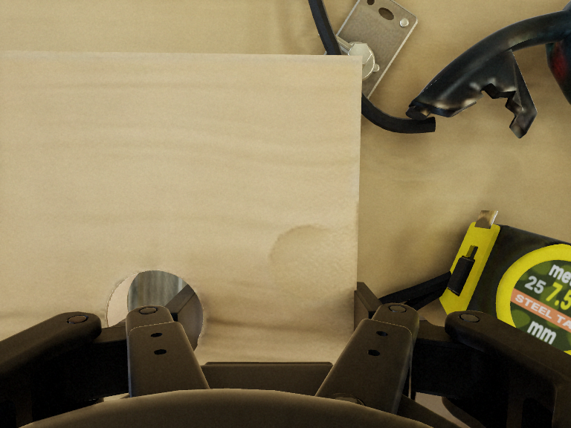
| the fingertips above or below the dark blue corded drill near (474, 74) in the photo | below |
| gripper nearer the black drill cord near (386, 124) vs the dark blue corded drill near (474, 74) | the black drill cord |
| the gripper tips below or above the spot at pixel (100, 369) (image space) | above |
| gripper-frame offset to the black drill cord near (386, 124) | right: 5.4 cm; up: 8.1 cm; forward: 2.2 cm |
